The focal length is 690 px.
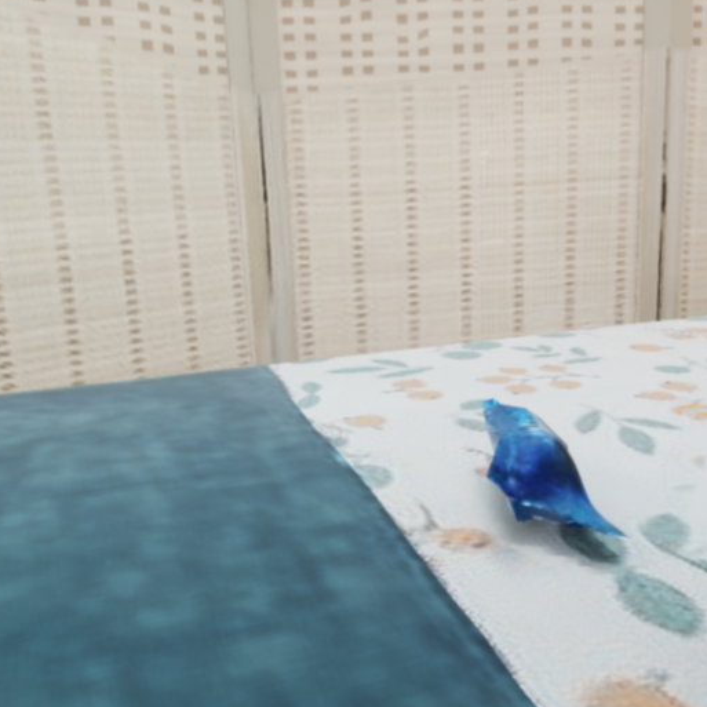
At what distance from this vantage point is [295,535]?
11.42 inches

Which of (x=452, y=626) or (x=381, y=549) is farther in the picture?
(x=381, y=549)

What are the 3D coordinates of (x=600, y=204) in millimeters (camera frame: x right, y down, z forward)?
(301, -185, 873)

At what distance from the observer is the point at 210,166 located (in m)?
0.742

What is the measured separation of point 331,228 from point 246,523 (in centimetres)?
56.3

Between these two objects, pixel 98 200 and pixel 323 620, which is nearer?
pixel 323 620

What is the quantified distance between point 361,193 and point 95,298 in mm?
333

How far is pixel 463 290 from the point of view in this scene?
2.842 feet

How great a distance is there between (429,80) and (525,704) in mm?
733

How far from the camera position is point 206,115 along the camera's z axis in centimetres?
73.0

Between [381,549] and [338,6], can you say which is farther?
[338,6]

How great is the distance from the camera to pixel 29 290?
2.048 ft

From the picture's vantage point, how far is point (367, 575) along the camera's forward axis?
26.0 cm

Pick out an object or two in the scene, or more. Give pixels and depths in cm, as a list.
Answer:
- blue packet (517, 436): 28.9 cm

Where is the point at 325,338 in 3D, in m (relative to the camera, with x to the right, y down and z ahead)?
(-0.035, -0.019, 0.846)

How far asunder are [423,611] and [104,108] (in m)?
0.591

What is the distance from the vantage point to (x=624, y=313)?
913 millimetres

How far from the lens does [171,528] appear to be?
298mm
